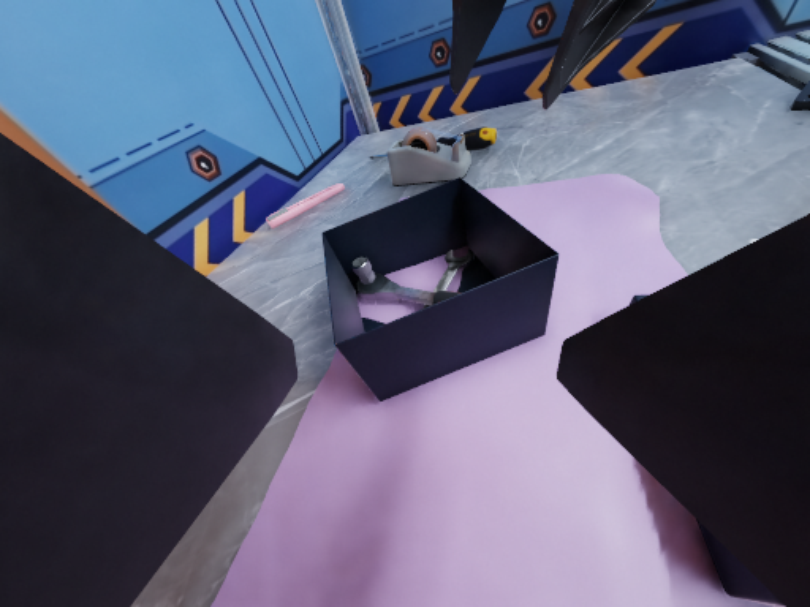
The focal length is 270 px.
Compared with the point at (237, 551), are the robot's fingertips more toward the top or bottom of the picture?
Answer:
The robot's fingertips are nearer the top of the picture than the point at (237, 551).
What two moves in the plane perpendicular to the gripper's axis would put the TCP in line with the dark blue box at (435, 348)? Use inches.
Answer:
To line the gripper up with the dark blue box at (435, 348) in its own frame, it should move 0.5 inches right and 1.6 inches down.
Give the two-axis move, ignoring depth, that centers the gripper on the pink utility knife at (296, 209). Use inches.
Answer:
Move 7.2 inches left and 1.9 inches up to align with the pink utility knife.
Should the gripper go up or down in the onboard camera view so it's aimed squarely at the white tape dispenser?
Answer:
Nudge it up.
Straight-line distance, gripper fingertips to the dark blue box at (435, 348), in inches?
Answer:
approx 3.7 inches
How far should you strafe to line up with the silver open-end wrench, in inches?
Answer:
2.0 inches right, approximately.
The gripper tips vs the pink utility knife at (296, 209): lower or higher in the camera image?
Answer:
The gripper tips are lower in the camera image.
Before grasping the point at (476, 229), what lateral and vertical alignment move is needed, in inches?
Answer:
About 2.2 inches right and 1.0 inches up.
